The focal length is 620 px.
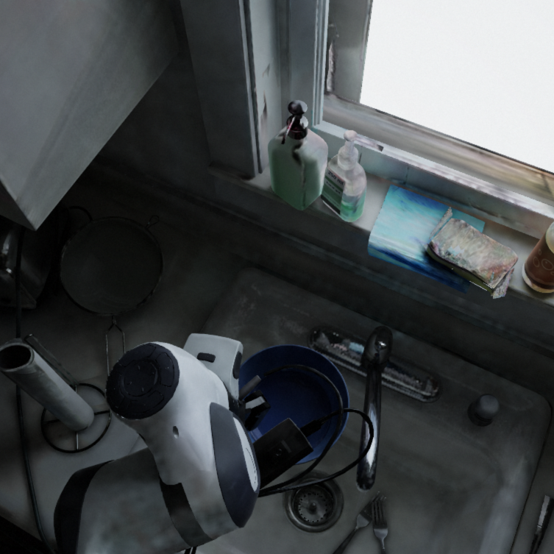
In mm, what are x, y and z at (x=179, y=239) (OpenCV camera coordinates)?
(-201, -77, 1262)

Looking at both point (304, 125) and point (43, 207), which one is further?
point (304, 125)

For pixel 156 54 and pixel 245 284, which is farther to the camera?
pixel 245 284

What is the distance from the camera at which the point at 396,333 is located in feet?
3.753

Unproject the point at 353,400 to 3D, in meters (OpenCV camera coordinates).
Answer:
(0.141, 0.229, 1.139)

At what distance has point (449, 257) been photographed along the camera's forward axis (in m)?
0.907

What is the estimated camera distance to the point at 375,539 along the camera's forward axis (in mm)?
1168

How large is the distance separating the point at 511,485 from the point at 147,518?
28.18 inches

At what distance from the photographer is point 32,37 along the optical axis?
1.972 feet

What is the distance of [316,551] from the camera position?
1.162m

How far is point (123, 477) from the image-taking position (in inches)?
20.90

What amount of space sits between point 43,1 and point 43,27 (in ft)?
0.079

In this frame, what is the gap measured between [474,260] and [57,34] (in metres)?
0.623

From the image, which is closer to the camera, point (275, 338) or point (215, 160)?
point (215, 160)

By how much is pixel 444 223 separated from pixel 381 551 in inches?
24.75

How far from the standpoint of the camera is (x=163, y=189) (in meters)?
1.211

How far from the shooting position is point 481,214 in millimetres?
959
